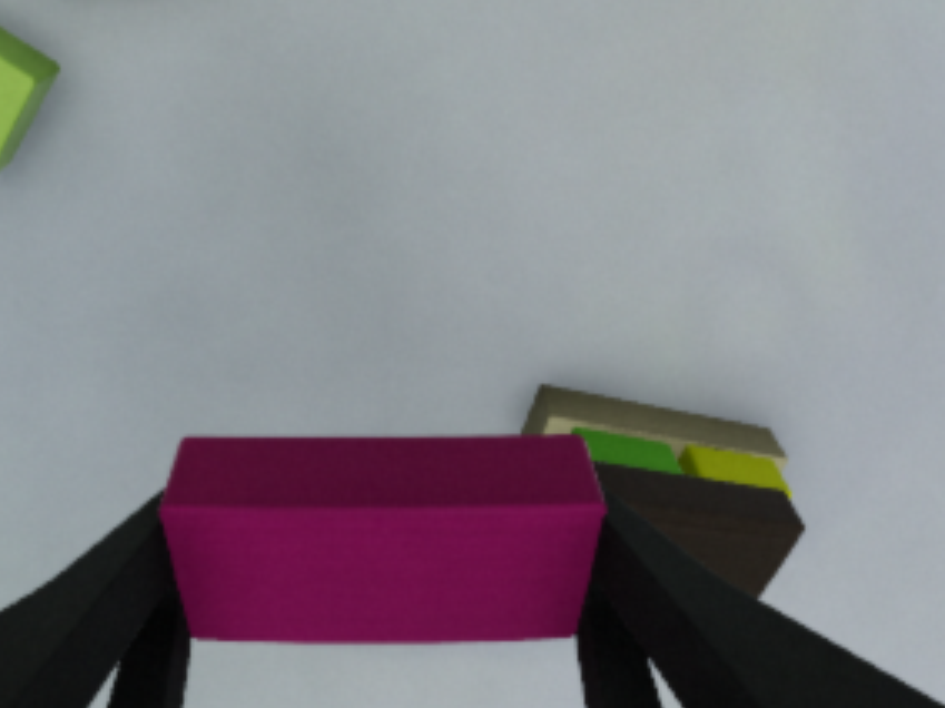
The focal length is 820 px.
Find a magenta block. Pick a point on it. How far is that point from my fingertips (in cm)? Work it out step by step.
Where the fingertips would meet: at (382, 519), depth ≈ 11.7 cm
Magenta block: at (245, 552), depth ≈ 10.2 cm
Ahead = object depth - fingertip depth = 10.2 - 11.7 = -1.5 cm
Right of the fingertips ≈ -1.8 cm
Down from the fingertips ≈ 0.2 cm
Total distance = √(ahead² + right² + down²) = √((-1.5)² + (-1.8)² + 0.2²) = 2.4 cm
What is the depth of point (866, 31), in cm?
15.9
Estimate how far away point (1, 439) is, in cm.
22.1
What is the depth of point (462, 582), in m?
0.105
